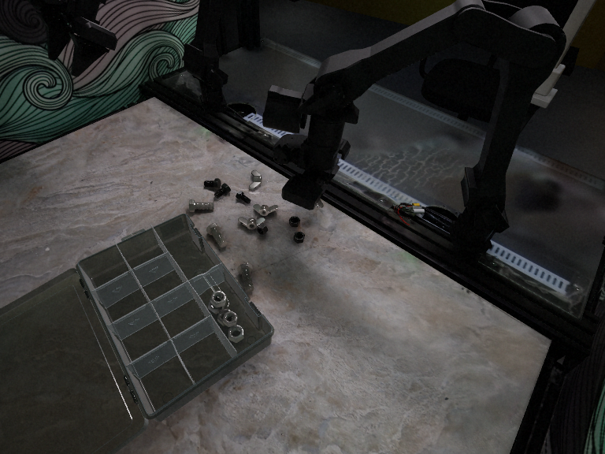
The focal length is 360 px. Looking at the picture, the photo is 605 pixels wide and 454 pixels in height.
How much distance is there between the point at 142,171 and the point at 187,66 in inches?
11.54

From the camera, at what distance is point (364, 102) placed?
1.058 m

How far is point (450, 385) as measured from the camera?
546mm

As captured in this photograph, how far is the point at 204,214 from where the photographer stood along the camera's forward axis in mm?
744

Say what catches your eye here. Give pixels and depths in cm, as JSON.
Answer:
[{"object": "screw", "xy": [244, 270], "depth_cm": 63.8}]

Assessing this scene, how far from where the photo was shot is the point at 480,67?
6.197 ft

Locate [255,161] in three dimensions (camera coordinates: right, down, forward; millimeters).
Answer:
(-113, -159, 864)

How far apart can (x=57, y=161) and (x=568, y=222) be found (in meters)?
1.154

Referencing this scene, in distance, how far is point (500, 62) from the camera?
1.607 feet

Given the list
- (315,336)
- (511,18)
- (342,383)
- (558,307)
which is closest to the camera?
(511,18)

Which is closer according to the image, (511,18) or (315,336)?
(511,18)

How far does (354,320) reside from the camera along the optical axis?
0.607m

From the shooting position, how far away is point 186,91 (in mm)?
1050

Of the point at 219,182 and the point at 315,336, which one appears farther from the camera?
the point at 219,182

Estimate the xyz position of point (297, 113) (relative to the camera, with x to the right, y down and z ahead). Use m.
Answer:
(-0.008, -0.177, 0.558)

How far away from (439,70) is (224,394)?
1.873m

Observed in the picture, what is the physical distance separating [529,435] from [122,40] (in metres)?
1.245

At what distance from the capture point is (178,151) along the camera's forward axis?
2.862ft
